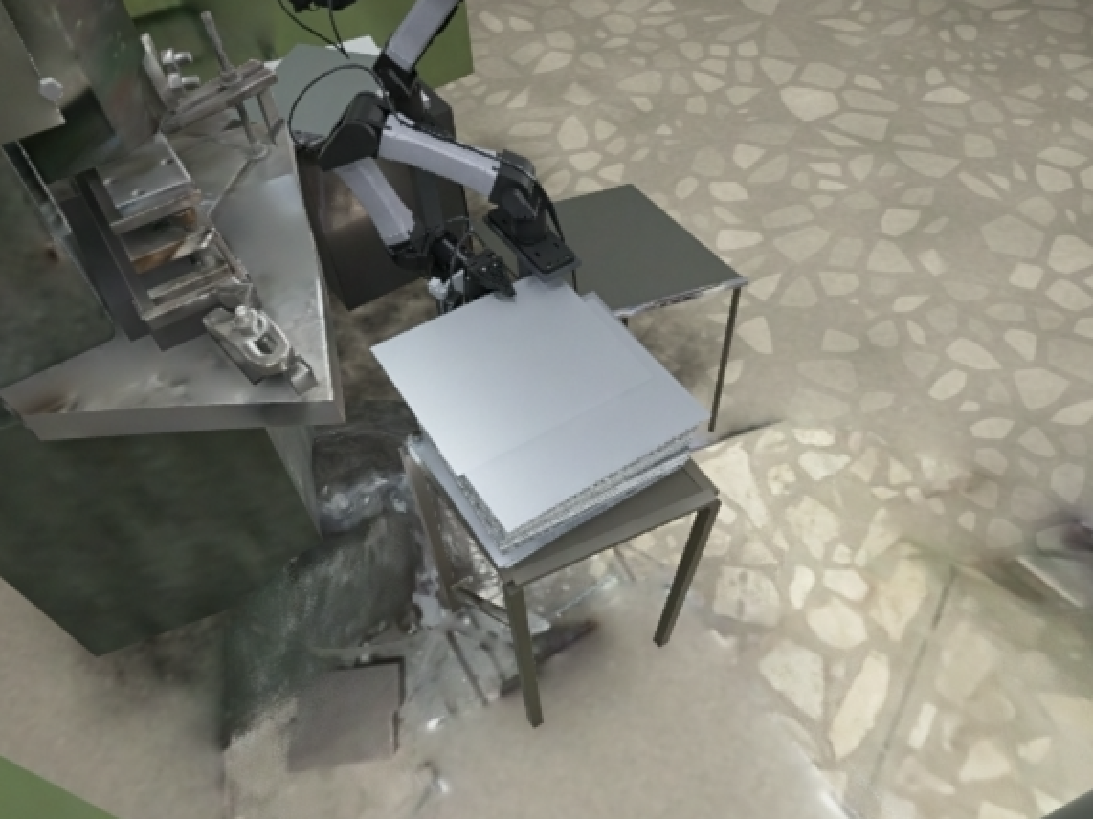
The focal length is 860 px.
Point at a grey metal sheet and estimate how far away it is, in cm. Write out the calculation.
Position in the image: (481, 408)
Edge pixels: (413, 412), (598, 318)
Apparent size = sqrt((598 - 413)^2 + (412 - 318)^2) = 208 px
Physical size ≈ 36.7 cm
Distance from the camera = focal length * physical size / apparent size = 860 * 36.7 / 208 = 151.7 cm
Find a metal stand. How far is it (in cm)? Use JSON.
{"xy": [605, 529], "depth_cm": 145.5}
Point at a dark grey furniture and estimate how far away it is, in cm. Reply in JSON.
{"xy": [624, 245], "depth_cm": 197.1}
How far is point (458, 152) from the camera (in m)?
1.417
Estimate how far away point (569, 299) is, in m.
1.528
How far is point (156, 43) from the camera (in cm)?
269.1
